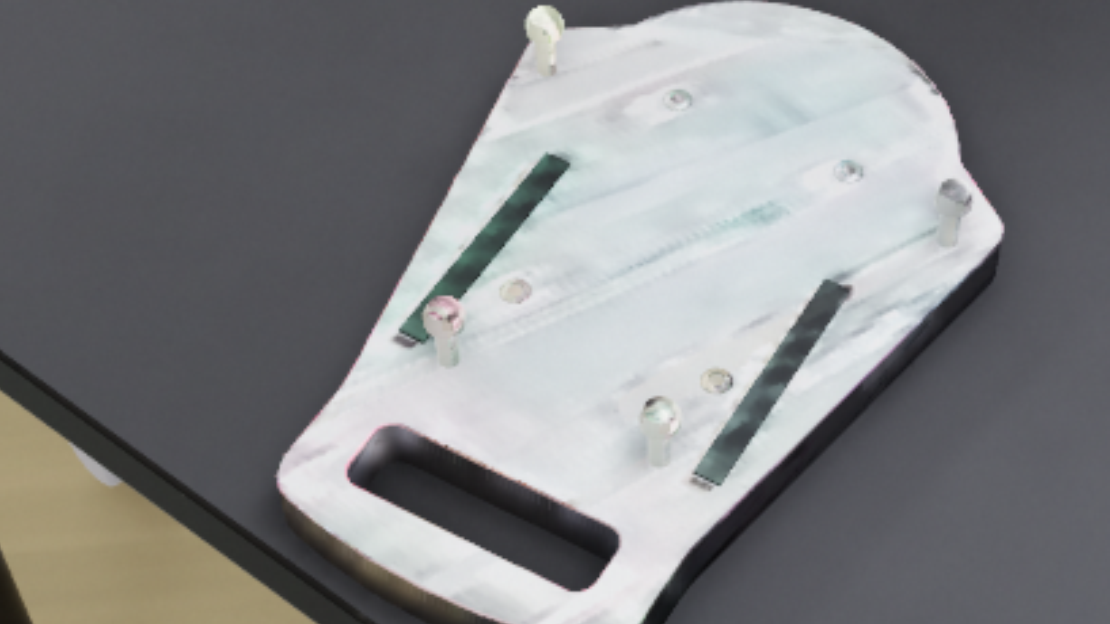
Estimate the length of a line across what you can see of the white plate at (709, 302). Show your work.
Physical size ≈ 16.0 cm
Opposite edges: (437, 210), (840, 434)
Size in pixels = √((840 − 437)² + (434 − 210)²) = 461 px
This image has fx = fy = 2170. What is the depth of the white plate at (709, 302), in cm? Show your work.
Depth = focal length × physical size / size in pixels = 2170 × 16.0 / 461 = 75.3 cm
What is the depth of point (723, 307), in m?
0.73
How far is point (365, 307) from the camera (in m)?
0.74
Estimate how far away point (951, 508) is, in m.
0.71
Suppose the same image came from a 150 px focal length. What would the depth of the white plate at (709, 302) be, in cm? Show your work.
Depth = focal length × physical size / size in pixels = 150 × 16.0 / 461 = 5.2 cm
